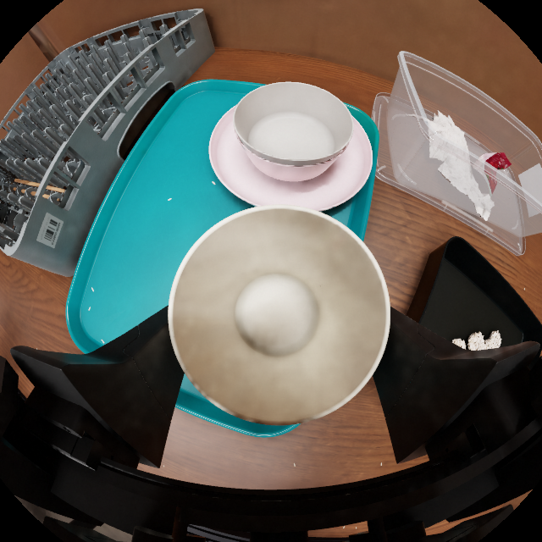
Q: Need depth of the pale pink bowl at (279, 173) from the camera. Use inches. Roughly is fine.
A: about 8in
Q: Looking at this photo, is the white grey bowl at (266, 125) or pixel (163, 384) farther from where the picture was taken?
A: the white grey bowl at (266, 125)
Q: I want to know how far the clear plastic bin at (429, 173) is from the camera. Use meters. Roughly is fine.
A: about 0.20m
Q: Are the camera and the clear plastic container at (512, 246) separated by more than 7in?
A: yep
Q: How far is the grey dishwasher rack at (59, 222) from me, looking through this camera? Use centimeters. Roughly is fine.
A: about 18cm
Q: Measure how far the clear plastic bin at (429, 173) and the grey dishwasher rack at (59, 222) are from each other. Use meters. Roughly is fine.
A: about 0.41m
